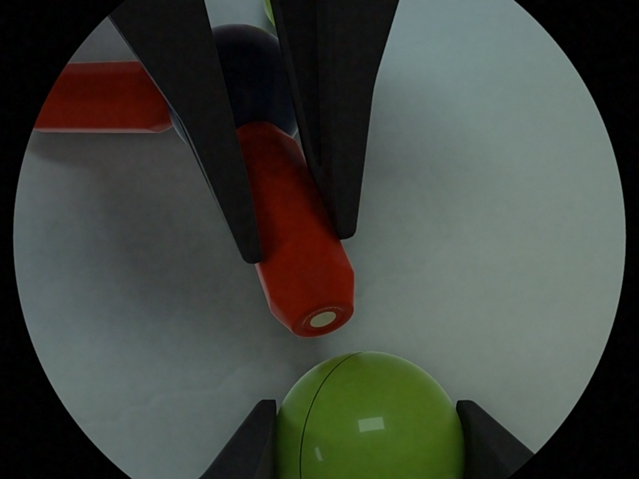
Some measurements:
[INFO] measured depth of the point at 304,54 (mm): 151
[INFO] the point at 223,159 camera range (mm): 125
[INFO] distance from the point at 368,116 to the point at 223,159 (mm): 27
